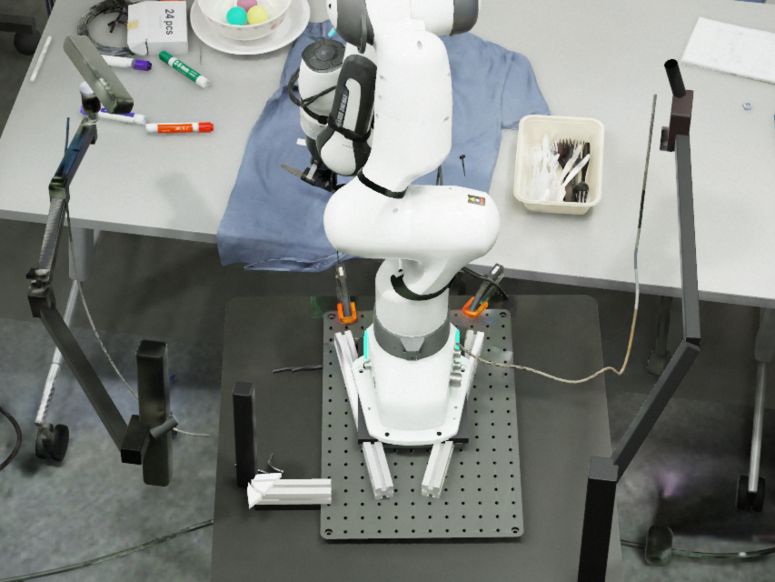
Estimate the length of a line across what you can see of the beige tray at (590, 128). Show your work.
Actual size: about 15.2 cm
Opposite edges: (516, 162), (603, 167)
Size in the image = sqrt((603 - 516)^2 + (167 - 162)^2) = 87 px
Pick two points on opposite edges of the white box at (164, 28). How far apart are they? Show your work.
Actual size: about 11.3 cm
Opposite edges: (127, 28), (187, 28)
Size in the image = 187 - 127 = 60 px
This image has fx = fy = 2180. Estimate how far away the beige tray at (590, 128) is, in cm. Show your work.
Distance from the camera = focal length * actual size / size in the image = 2180 * 15.2 / 87 = 380.9 cm
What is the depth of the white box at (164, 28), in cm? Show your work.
Distance from the camera = focal length * actual size / size in the image = 2180 * 11.3 / 60 = 410.6 cm
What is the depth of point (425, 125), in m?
3.059
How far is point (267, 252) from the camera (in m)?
3.769
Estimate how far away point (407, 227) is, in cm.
314.7
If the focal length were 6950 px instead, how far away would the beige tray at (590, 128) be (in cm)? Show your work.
Distance from the camera = focal length * actual size / size in the image = 6950 * 15.2 / 87 = 1214.3 cm
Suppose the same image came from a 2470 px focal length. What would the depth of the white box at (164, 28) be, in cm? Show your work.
Distance from the camera = focal length * actual size / size in the image = 2470 * 11.3 / 60 = 465.2 cm
